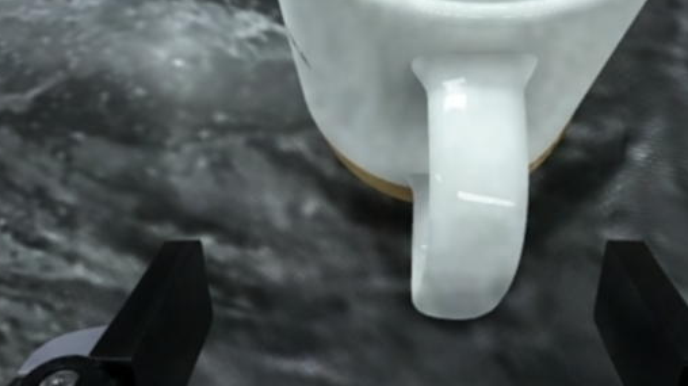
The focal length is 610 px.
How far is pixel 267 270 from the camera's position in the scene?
0.670 feet

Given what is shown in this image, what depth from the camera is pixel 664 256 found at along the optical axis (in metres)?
0.195

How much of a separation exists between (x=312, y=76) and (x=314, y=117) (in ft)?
0.101

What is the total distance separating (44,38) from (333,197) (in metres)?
0.130

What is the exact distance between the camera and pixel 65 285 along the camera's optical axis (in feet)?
0.682

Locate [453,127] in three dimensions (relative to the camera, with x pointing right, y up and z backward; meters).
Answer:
(0.019, 0.011, -0.103)

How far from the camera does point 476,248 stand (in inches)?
4.08

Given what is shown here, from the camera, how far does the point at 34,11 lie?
0.248 meters

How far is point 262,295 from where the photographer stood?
20.1 centimetres

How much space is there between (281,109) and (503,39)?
132 mm

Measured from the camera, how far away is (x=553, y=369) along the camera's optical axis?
186mm

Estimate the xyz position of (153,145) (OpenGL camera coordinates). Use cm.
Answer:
(-6.7, 1.7, -22.3)

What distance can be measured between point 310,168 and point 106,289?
7.8 cm

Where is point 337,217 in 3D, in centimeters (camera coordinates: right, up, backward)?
(-0.2, -0.8, -20.9)

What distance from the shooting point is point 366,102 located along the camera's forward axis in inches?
5.38

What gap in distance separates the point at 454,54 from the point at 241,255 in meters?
0.121

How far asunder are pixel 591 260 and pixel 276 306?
10.4 centimetres

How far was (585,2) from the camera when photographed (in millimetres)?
98
